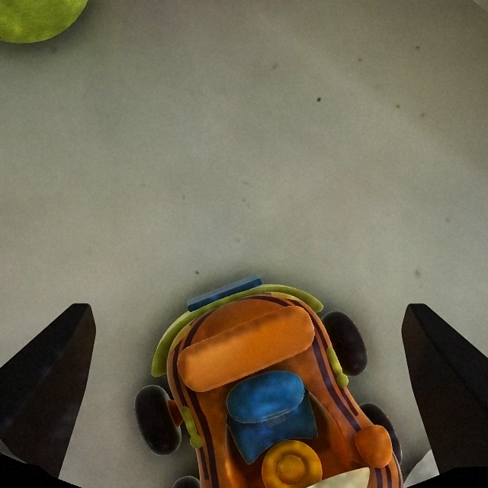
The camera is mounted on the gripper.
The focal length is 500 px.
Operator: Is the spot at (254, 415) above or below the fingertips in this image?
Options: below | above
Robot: below
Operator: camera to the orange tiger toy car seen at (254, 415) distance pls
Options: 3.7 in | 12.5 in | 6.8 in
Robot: 6.8 in
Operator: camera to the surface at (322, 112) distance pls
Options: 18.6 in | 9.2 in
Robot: 9.2 in
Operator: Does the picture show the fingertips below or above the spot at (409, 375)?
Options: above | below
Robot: above
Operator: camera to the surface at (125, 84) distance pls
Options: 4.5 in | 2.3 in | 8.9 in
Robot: 8.9 in
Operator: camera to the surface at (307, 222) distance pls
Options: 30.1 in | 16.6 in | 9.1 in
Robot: 9.1 in
